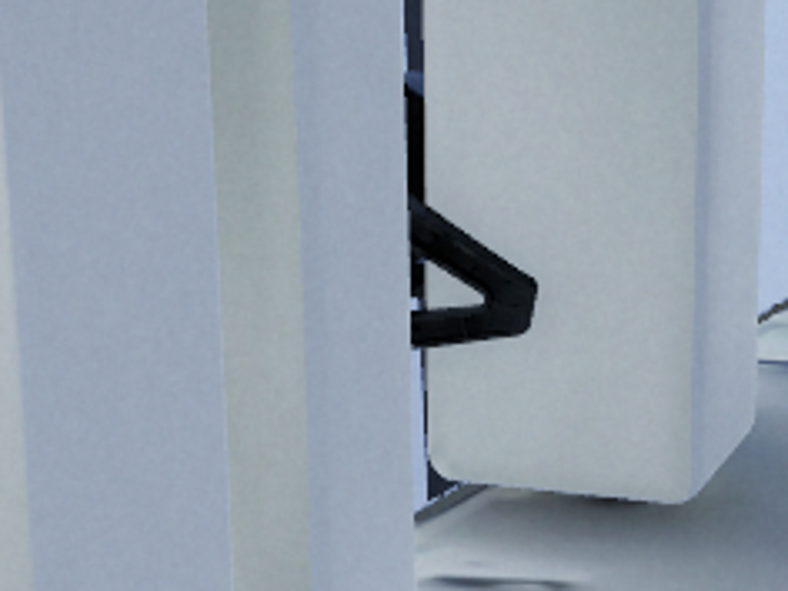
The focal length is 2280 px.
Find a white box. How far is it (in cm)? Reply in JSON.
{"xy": [656, 28], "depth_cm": 54.4}
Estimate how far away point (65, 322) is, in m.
0.324
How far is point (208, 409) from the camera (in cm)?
36.7
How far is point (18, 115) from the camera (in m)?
0.311
